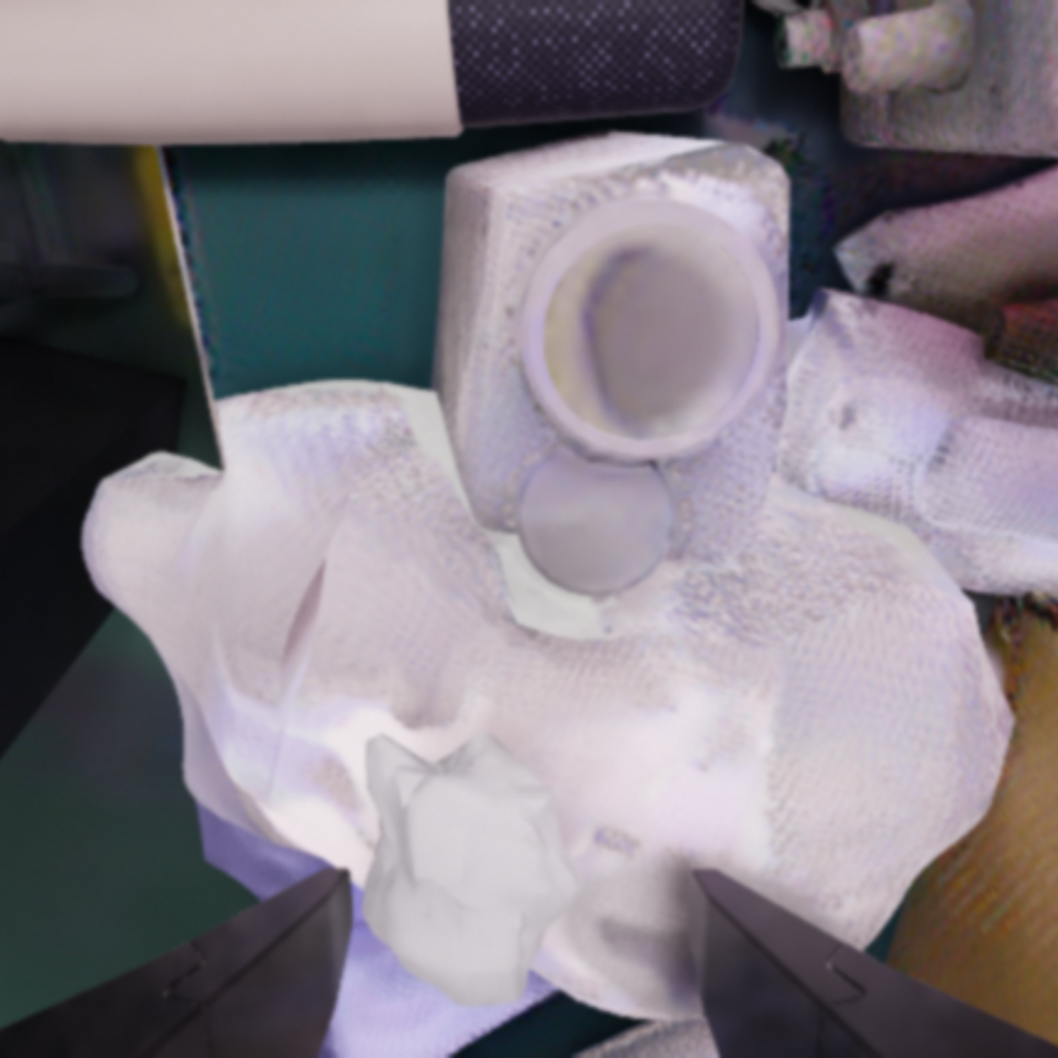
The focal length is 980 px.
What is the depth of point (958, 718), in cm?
17.1
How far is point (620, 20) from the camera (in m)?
0.168
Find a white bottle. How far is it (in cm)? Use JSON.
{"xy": [603, 353], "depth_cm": 14.7}
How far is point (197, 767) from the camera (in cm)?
23.7
